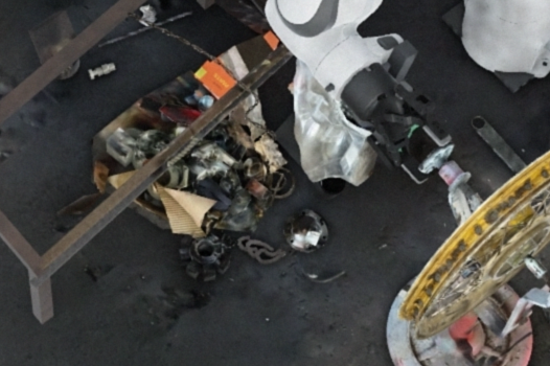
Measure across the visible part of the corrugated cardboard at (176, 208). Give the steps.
Actual span ~ 5.9 cm
Edges: (170, 227), (182, 191)
Span in the image = sqrt((182 - 170)**2 + (227 - 191)**2) = 38 px
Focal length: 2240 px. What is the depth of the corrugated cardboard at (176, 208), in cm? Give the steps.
Depth = focal length * actual span / span in the image = 2240 * 5.9 / 38 = 347.8 cm
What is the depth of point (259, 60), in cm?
355.5
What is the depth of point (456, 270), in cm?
290.8
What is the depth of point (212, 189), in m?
3.446
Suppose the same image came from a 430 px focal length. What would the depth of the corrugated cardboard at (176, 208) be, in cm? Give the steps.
Depth = focal length * actual span / span in the image = 430 * 5.9 / 38 = 66.8 cm
